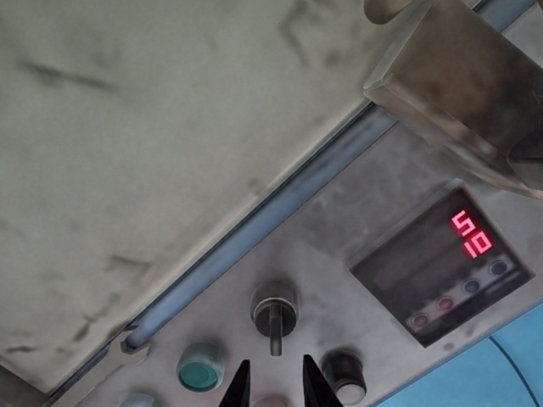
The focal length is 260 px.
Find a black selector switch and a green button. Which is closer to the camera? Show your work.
Black selector switch: at (280, 318), depth ≈ 13.3 cm
Green button: at (193, 372), depth ≈ 16.4 cm
Depths: 13.3 < 16.4
Closer to the camera: black selector switch
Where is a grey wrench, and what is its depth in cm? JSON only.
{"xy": [82, 386], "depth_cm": 17.8}
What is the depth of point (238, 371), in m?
0.11
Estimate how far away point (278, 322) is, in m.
0.13
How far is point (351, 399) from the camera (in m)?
0.16
